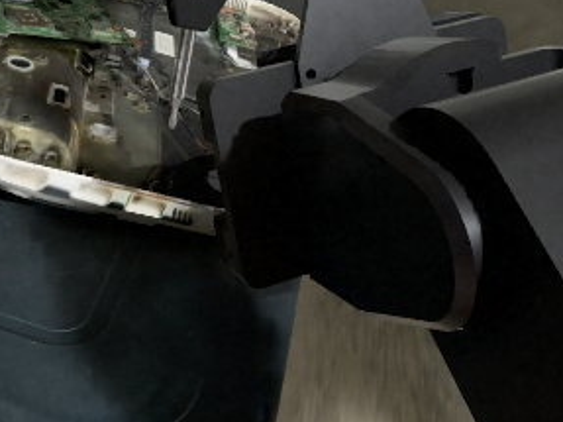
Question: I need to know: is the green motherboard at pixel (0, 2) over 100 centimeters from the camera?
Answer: no

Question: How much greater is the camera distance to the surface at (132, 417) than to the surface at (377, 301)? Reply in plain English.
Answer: My estimate is 10.0 centimeters.

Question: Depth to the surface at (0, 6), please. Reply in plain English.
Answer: It's roughly 45.1 centimeters from the lens.

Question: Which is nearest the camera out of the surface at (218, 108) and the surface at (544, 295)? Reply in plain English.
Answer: The surface at (544, 295), it seems.

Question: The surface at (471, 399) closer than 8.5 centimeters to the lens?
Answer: no

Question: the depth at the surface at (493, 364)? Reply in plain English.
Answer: About 19.2 centimeters from the camera.

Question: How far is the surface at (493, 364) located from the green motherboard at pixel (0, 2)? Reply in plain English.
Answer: My estimate is 35.1 centimeters.

